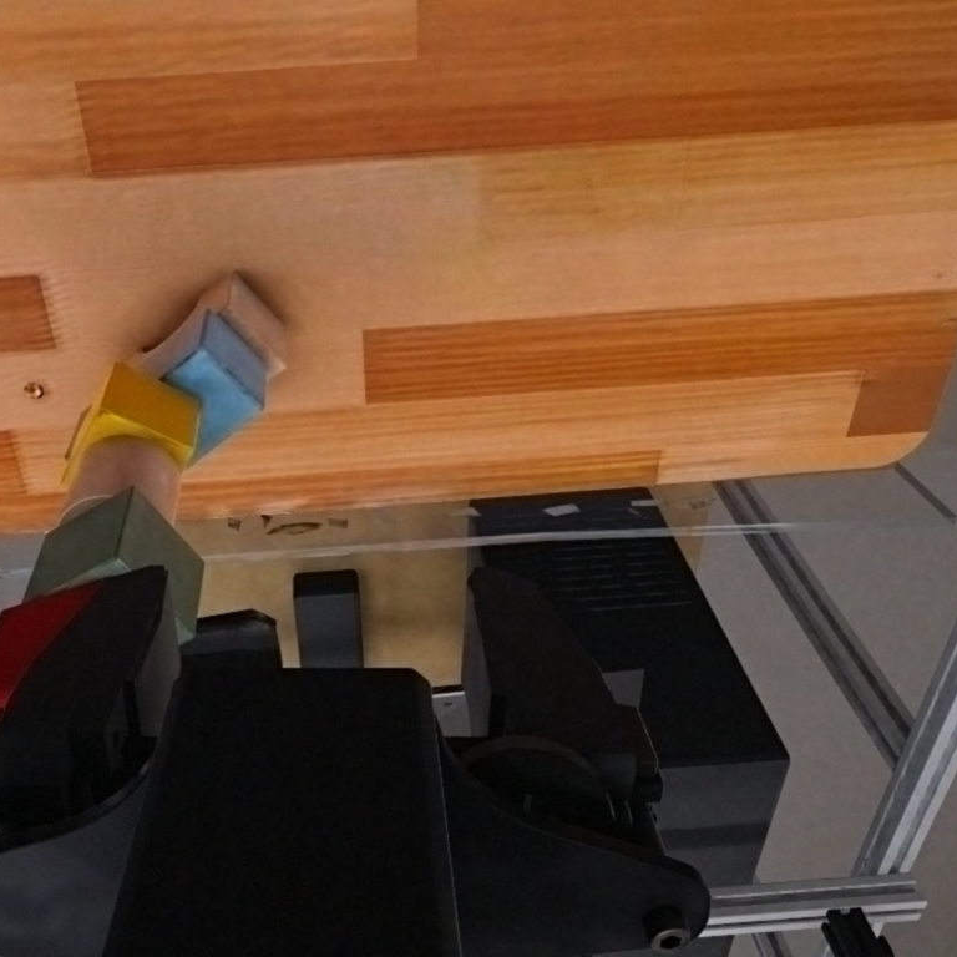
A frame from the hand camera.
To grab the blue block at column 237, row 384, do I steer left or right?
Left.
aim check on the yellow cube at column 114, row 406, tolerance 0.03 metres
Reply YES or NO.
NO.
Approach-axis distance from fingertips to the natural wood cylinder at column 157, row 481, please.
7.8 centimetres.
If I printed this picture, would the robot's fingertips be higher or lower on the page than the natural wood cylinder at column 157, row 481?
Lower.
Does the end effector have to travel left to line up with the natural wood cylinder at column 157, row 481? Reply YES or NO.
YES.
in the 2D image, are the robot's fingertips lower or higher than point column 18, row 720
Higher.
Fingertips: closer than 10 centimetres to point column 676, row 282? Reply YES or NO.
NO.
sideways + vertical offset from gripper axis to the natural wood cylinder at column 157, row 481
Left by 4.5 centimetres, down by 1.1 centimetres.
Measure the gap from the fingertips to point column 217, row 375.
12.8 centimetres.
